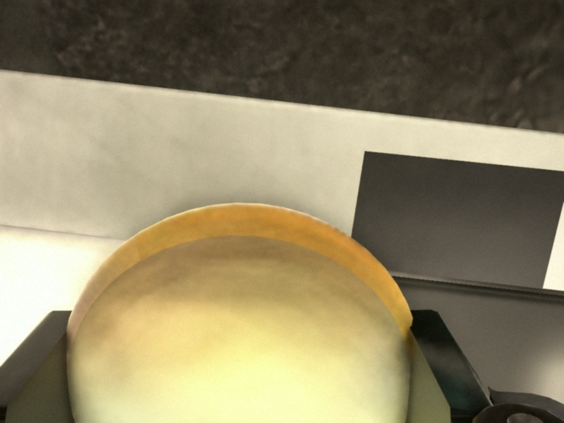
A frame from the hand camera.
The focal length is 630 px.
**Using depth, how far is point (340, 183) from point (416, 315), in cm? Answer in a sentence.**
In the real scene, point (340, 183) and point (416, 315) are separated by 3.9 centimeters, point to point.

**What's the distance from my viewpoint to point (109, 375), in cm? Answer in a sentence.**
From the viewpoint of this photo, point (109, 375) is 10.3 centimeters away.

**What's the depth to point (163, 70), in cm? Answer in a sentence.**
Measured from the camera, point (163, 70) is 90.2 centimeters away.

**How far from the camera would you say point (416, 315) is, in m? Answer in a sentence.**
From the lens, point (416, 315) is about 0.112 meters away.

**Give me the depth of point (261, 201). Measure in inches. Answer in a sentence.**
In this image, the depth of point (261, 201) is roughly 5.6 inches.

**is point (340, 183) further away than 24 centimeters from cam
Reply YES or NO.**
NO

